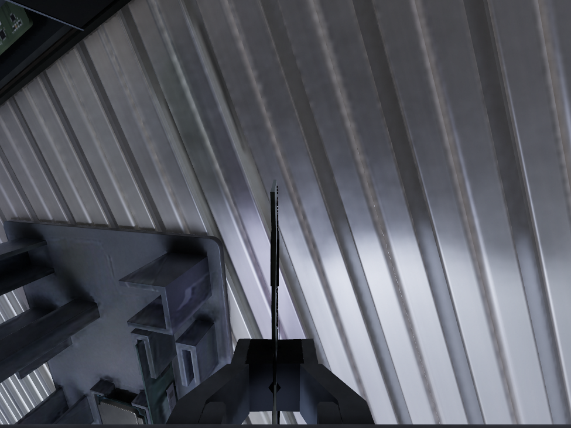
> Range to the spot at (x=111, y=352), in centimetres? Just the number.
22.3
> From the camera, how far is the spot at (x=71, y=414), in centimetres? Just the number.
24.0
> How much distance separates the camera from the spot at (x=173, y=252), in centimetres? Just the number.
17.4
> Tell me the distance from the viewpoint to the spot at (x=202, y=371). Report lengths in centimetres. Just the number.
17.0
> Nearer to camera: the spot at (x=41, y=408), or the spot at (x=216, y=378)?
spot at (x=216, y=378)
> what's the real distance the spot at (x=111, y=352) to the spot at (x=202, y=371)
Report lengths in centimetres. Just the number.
11.1
